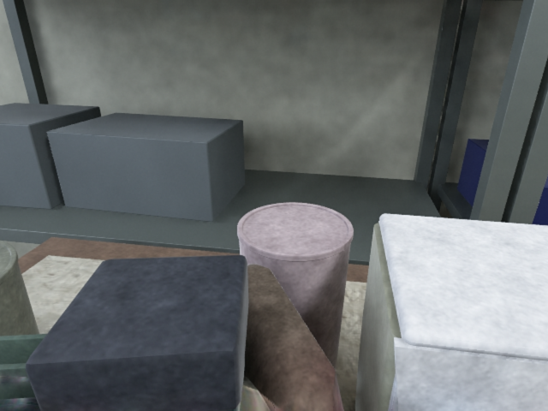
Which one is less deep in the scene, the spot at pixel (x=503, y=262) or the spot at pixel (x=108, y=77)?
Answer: The spot at pixel (x=503, y=262).
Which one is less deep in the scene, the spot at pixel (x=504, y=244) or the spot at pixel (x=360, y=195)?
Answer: The spot at pixel (x=504, y=244).
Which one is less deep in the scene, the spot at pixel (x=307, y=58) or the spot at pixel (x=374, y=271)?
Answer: The spot at pixel (x=374, y=271).
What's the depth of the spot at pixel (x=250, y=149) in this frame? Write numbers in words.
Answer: Ninety-six centimetres.
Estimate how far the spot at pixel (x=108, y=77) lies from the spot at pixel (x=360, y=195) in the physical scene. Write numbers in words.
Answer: Seventy centimetres.
